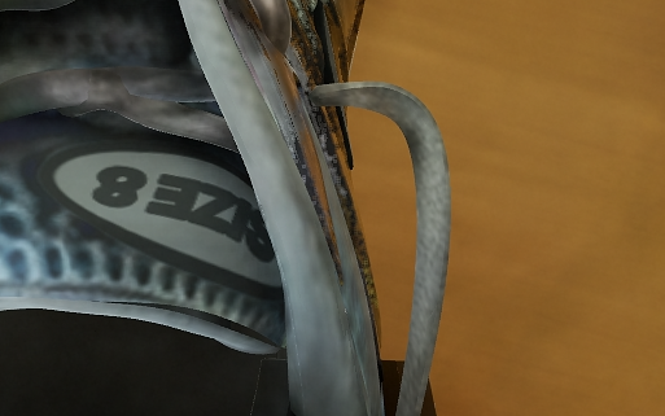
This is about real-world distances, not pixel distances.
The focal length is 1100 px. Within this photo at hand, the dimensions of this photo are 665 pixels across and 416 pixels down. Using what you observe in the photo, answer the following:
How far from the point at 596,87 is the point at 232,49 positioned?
175 millimetres

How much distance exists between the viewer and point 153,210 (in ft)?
0.42

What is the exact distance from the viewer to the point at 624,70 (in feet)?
0.94

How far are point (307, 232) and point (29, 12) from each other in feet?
0.15

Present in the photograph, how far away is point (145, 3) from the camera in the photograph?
14.9 cm

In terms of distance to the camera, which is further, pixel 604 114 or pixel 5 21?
pixel 604 114

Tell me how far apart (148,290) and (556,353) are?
0.16 metres

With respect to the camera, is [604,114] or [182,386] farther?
[604,114]

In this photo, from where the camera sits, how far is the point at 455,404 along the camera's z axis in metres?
0.26

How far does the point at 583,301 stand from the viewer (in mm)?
271

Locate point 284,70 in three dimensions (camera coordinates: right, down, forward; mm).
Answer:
(-6, -17, 137)

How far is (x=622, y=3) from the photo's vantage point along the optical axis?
292mm

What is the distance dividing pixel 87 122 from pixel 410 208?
0.479ft

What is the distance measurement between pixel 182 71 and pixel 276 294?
3.0 centimetres

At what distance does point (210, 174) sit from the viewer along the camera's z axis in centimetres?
13.7

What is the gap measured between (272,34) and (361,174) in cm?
13.4

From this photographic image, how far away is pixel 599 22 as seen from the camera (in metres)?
0.29

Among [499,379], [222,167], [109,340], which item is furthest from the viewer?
[499,379]

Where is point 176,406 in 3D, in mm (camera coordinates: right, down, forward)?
(-29, 37, 206)

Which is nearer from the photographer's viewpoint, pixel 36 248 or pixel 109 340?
pixel 36 248

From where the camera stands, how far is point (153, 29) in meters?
0.15

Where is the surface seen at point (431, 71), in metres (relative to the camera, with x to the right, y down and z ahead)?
(0.025, -0.034, 0.280)

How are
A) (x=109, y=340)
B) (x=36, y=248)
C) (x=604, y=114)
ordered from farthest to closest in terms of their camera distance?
(x=604, y=114)
(x=109, y=340)
(x=36, y=248)
